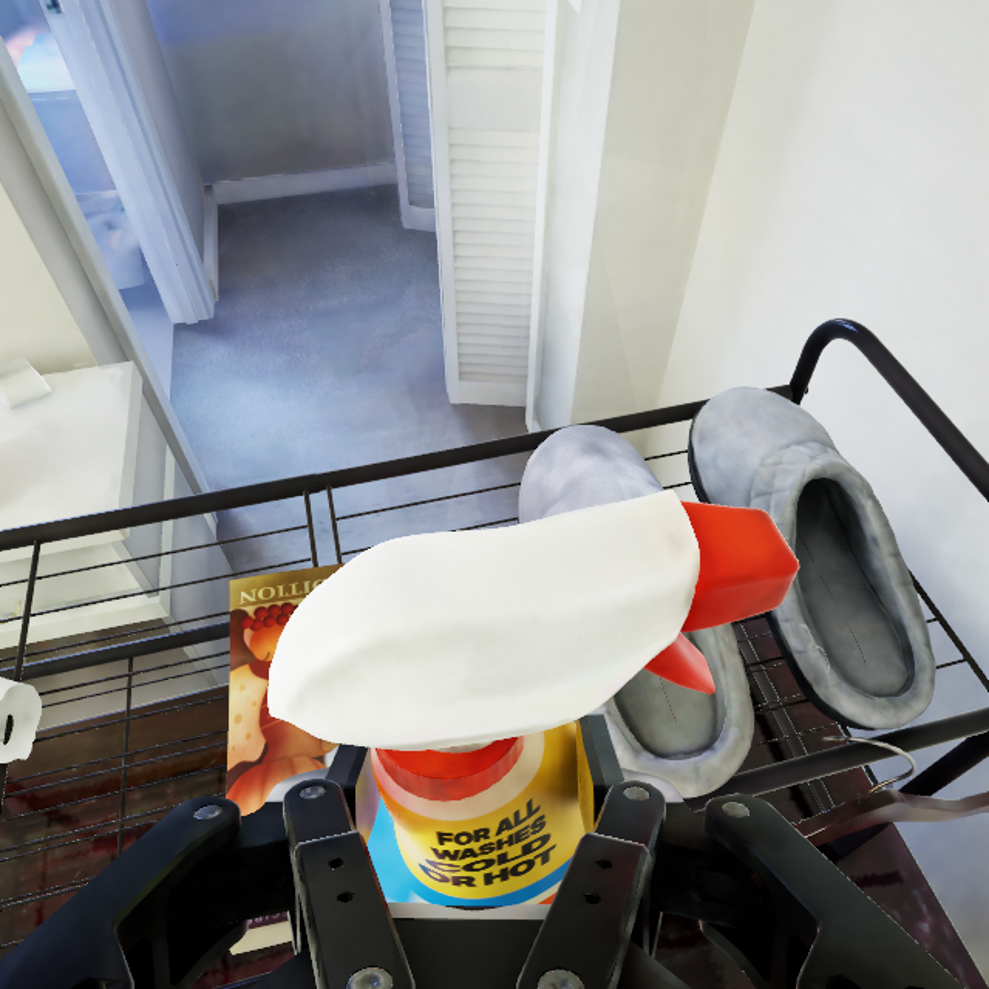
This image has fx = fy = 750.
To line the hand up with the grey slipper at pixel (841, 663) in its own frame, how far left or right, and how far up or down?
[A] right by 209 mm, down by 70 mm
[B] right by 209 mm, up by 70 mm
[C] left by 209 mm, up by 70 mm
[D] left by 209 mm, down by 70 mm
A

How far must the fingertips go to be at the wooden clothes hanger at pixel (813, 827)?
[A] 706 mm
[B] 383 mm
B

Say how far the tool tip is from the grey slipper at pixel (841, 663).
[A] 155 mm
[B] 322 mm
B

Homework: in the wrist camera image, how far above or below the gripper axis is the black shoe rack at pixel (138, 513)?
up by 1 mm

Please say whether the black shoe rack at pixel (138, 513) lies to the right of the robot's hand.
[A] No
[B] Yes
A

